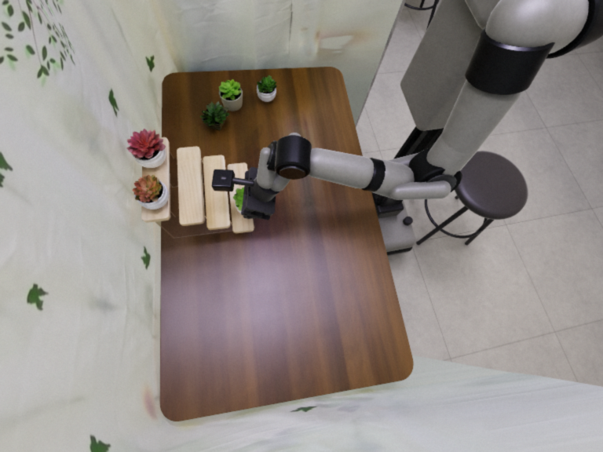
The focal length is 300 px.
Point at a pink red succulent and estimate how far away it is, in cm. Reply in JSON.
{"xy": [148, 147], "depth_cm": 60.7}
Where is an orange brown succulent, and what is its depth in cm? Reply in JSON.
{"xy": [145, 193], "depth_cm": 56.5}
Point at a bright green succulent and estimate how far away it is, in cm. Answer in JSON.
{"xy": [229, 98], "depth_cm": 89.7}
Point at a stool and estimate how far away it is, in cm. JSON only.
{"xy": [484, 194], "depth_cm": 123.0}
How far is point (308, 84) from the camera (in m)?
0.998
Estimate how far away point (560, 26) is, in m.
0.353
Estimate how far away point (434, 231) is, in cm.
148.9
